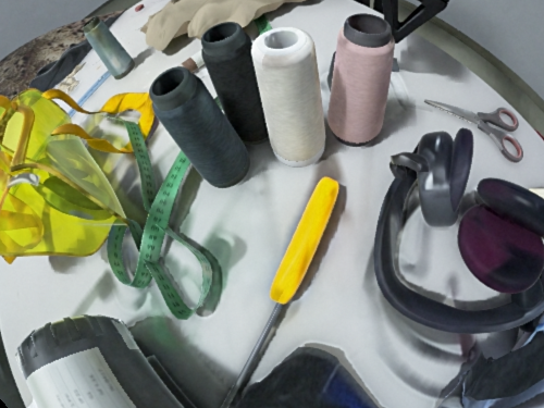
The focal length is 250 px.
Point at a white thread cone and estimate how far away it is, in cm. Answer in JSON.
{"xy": [292, 82], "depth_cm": 14.1}
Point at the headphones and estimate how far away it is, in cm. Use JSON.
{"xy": [491, 243], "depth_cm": 13.3}
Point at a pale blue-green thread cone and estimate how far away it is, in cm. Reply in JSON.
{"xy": [108, 41], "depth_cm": 30.0}
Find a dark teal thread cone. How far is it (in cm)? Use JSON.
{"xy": [185, 94], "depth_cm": 13.9}
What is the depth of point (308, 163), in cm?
22.7
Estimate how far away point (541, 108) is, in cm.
95.2
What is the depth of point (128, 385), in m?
0.098
